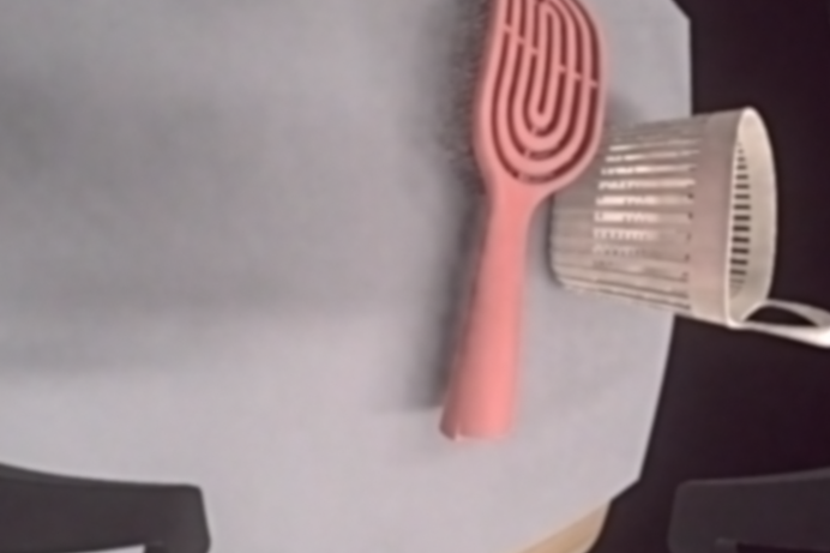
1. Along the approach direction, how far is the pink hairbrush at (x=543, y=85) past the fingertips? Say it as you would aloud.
ninety-six millimetres
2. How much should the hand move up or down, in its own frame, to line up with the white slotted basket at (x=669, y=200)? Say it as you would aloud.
one hundred ten millimetres up
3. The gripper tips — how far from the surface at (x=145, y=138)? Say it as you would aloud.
one hundred thirty-three millimetres
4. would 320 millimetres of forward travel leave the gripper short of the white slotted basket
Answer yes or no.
no
